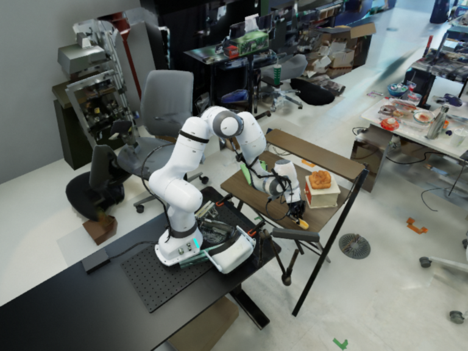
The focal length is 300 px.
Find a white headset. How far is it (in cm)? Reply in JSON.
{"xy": [234, 250], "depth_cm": 127.0}
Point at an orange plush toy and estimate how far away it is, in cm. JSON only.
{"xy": [325, 177], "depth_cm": 155.4}
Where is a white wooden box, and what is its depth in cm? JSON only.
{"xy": [320, 195], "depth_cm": 156.8}
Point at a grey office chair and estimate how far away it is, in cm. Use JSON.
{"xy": [163, 117], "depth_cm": 243.7}
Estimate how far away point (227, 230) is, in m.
1.470
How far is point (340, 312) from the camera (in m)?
1.902
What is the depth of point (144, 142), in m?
2.483
